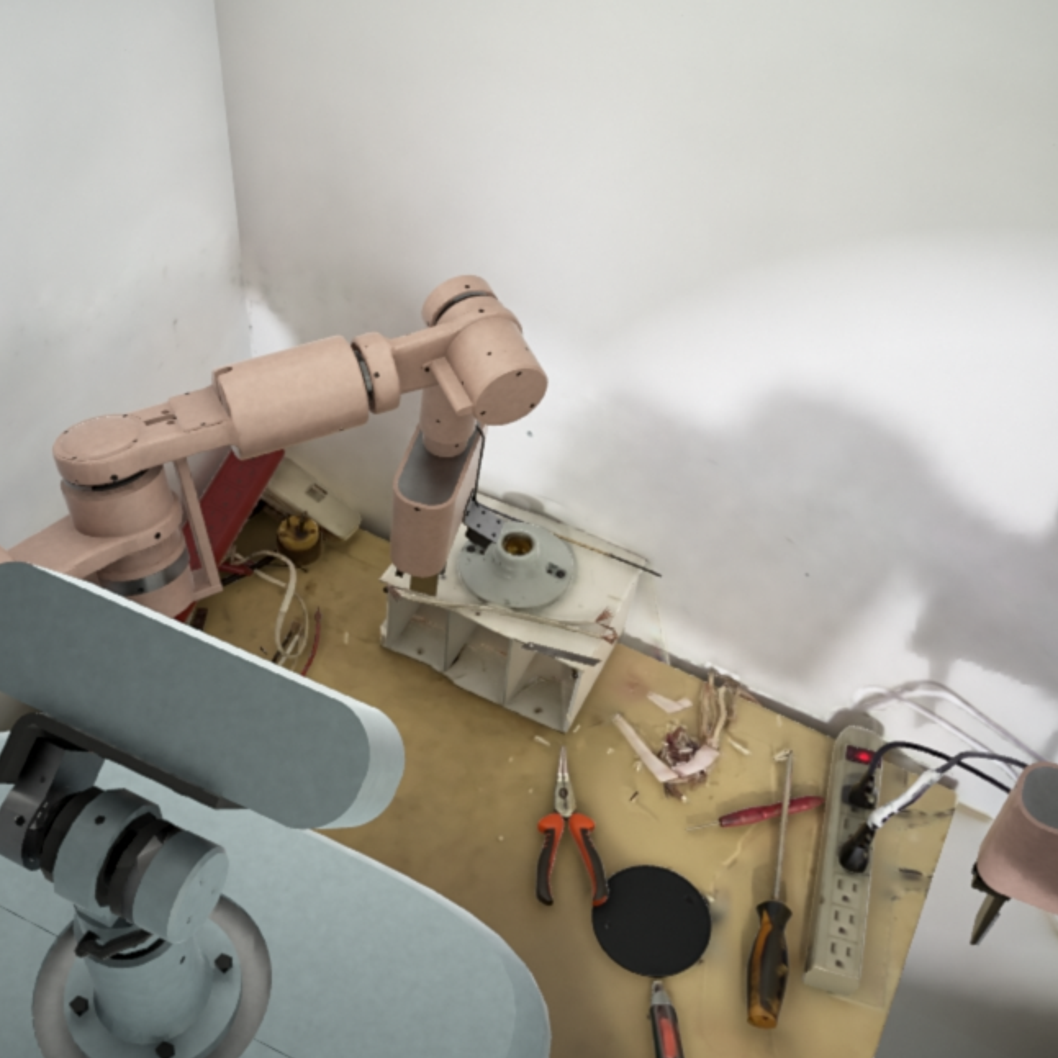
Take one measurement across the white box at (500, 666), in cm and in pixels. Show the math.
Actual span ≈ 22.6 cm
Opposite edges: (381, 639), (590, 687)
Apparent span = sqrt((590 - 381)^2 + (687 - 639)^2) = 214 px
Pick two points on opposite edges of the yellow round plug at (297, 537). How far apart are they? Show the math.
Actual span ≈ 5.6 cm
Opposite edges: (280, 524), (320, 556)
Apparent span = sqrt((320 - 280)^2 + (556 - 524)^2) = 51 px
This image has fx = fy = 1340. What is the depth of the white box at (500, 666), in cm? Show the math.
Distance from the camera = focal length * actual span / apparent span = 1340 * 22.6 / 214 = 141.5 cm
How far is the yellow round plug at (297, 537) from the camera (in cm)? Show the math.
Distance from the camera = focal length * actual span / apparent span = 1340 * 5.6 / 51 = 147.1 cm
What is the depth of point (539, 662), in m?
1.374
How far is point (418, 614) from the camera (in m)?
1.407
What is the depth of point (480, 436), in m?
1.116
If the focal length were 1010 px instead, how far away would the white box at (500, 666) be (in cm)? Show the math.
Distance from the camera = focal length * actual span / apparent span = 1010 * 22.6 / 214 = 106.7 cm
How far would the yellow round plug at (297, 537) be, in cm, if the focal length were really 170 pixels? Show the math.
Distance from the camera = focal length * actual span / apparent span = 170 * 5.6 / 51 = 18.7 cm
